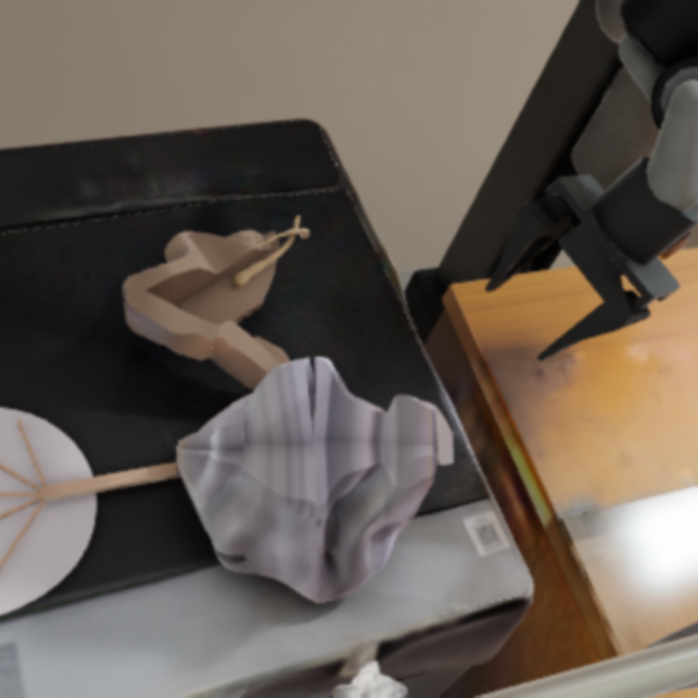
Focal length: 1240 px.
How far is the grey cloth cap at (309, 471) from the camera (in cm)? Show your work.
Actual size ≈ 16.3 cm
Opposite edges: (221, 412), (399, 533)
Size in the image = √((399 − 221)² + (533 − 412)²) = 215 px
Depth = focal length × actual size / size in the image = 1240 × 16.3 / 215 = 94.0 cm
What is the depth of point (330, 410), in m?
0.926
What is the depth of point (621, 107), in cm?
135.3
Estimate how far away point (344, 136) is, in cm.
241.7
